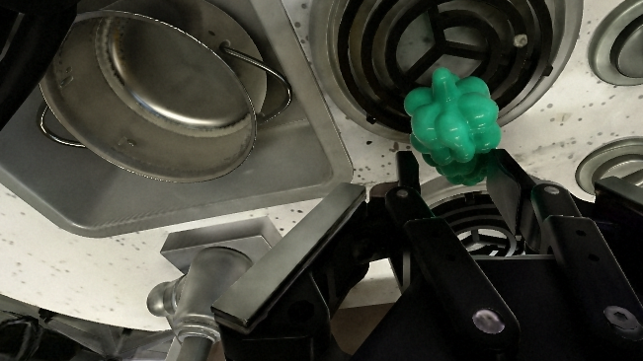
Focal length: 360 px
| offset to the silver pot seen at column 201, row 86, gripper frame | 0.172 meters to the left; 0.007 meters up; 0.125 meters forward |
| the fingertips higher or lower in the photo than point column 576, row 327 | higher |
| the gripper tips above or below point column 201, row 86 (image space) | below |
